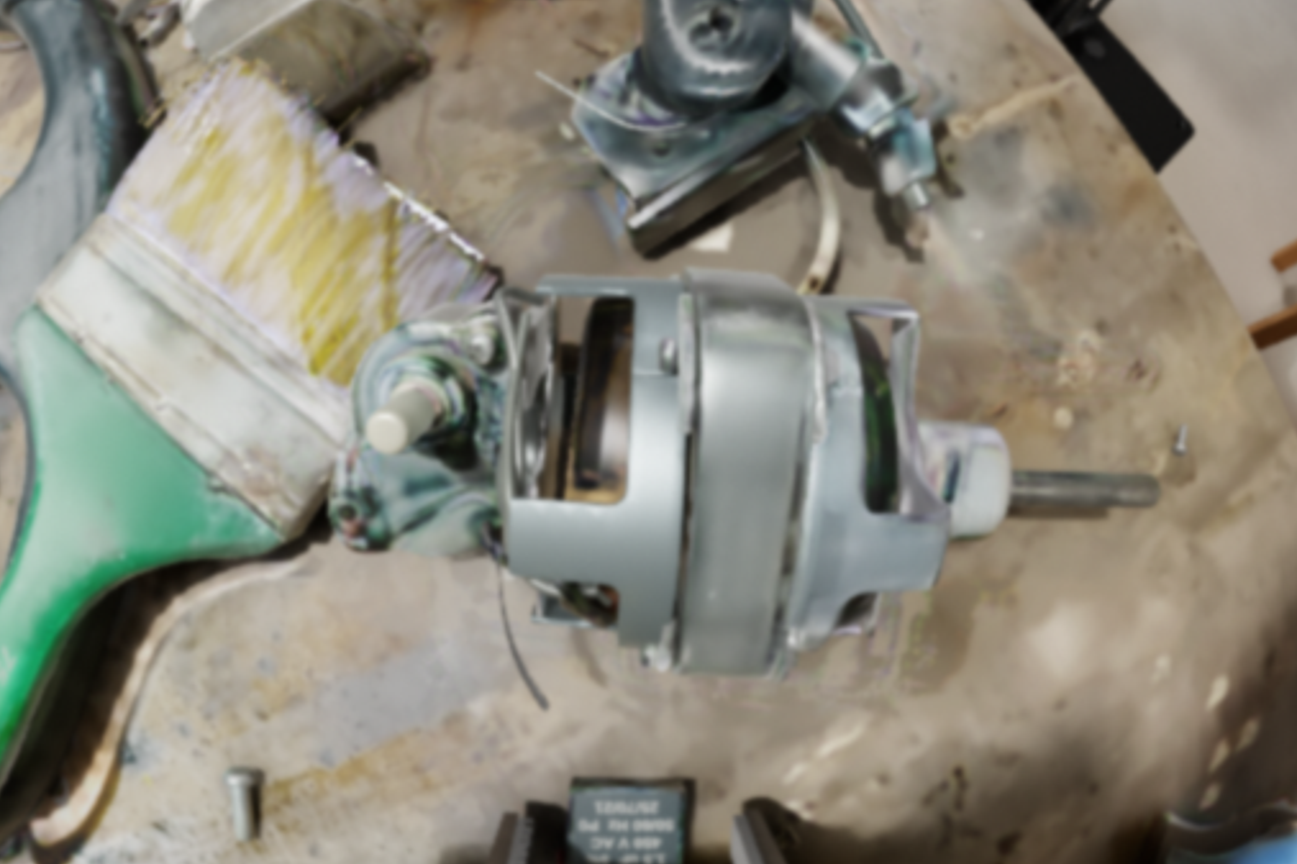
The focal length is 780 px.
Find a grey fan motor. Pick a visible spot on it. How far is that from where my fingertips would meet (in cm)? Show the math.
Where the fingertips would meet: pixel (631, 837), depth: about 16.5 cm
Grey fan motor: pixel (765, 416), depth: about 11.9 cm
Forward = object depth - fingertip depth = 11.9 - 16.5 = -4.6 cm
Right of the fingertips: about 1.8 cm
Down from the fingertips: about -10.6 cm
Distance = sqrt(forward^2 + right^2 + down^2) = sqrt((-4.6)^2 + 1.8^2 + (-10.6)^2) = 11.7 cm
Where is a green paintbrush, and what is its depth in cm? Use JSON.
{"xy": [137, 403], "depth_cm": 17.1}
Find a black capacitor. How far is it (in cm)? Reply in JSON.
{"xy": [608, 844], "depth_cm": 16.6}
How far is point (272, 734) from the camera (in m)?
0.183
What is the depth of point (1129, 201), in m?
0.224
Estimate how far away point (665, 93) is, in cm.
19.4
